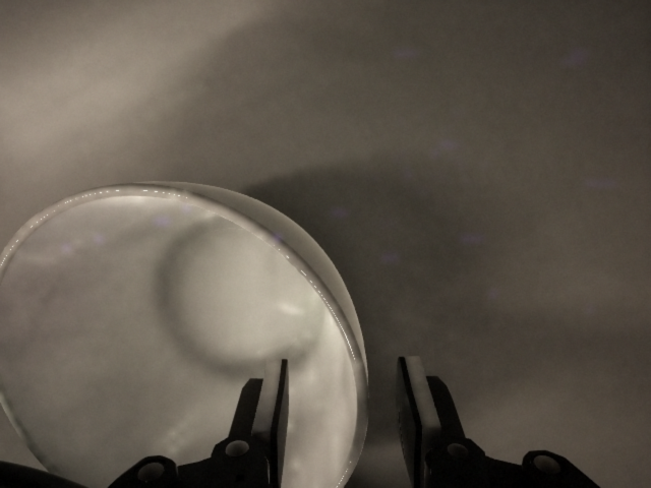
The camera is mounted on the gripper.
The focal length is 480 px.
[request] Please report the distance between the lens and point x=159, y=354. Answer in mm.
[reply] Approximately 219 mm
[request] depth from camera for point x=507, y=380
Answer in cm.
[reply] Approximately 21.1 cm
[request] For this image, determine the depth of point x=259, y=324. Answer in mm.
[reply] Approximately 219 mm
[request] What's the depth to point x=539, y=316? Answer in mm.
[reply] Approximately 200 mm
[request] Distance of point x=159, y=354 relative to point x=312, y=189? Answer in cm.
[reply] Approximately 10.4 cm
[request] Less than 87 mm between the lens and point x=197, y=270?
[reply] No
